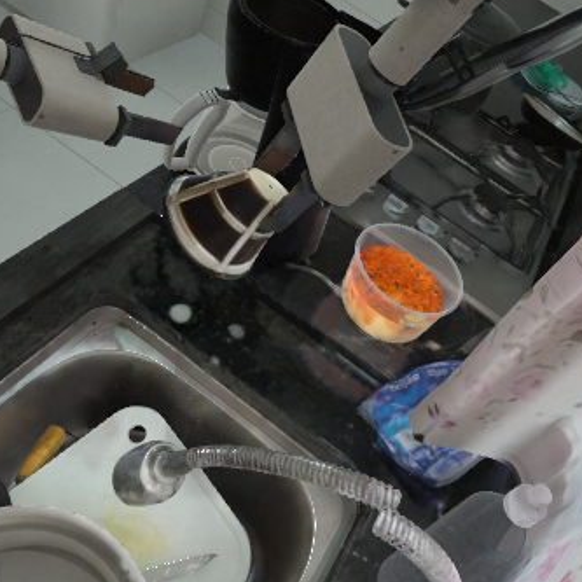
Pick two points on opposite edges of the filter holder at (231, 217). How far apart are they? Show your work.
Real span ≈ 11.7 cm
Opposite edges: (169, 180), (266, 241)
Apparent span = √((266 − 169)² + (241 − 180)²) = 115 px
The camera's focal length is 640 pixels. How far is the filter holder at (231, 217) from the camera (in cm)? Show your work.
Distance from the camera = focal length × real span / apparent span = 640 × 11.7 / 115 = 65.1 cm
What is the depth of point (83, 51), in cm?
70.5
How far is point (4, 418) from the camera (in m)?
0.70
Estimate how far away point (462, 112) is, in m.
1.28
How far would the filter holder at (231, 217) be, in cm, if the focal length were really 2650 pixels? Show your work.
Distance from the camera = focal length × real span / apparent span = 2650 × 11.7 / 115 = 269.6 cm
